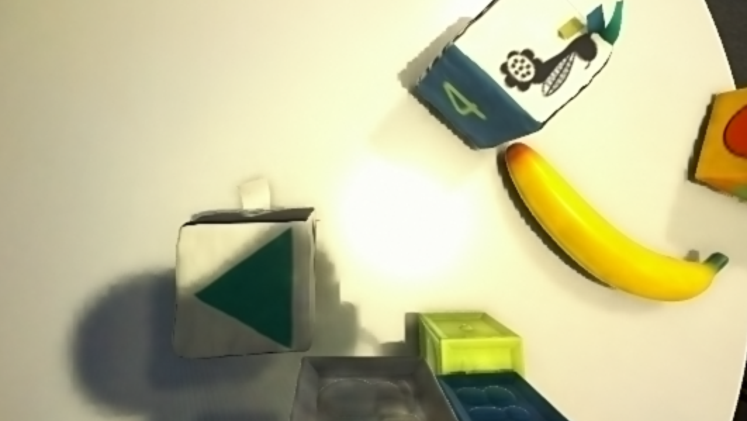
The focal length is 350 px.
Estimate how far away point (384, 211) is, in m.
0.284
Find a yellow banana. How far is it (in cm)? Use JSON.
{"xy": [562, 220], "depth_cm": 25.5}
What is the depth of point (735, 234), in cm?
28.7
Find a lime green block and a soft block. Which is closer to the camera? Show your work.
Lime green block: pixel (438, 338), depth ≈ 22.7 cm
Soft block: pixel (262, 283), depth ≈ 19.8 cm
Depths: 19.8 < 22.7
Answer: soft block
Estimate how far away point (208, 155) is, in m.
0.287
